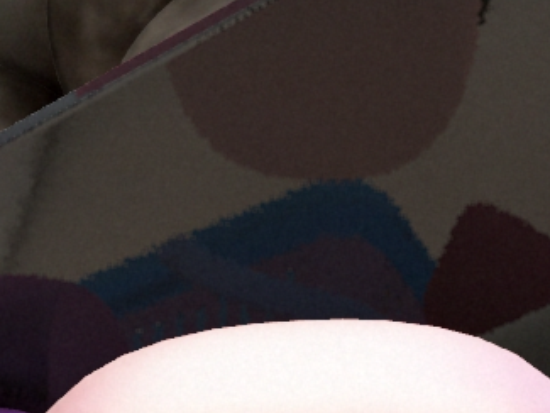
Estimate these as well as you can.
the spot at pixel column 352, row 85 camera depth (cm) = 13.8
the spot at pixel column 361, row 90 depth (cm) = 13.9
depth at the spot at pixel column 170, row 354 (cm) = 8.6
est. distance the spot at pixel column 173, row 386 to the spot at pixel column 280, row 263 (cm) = 8.0
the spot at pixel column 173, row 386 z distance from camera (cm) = 8.3
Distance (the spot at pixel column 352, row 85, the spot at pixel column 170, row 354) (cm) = 6.3
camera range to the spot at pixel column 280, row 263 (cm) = 16.2
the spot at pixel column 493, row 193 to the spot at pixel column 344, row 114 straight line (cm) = 2.7
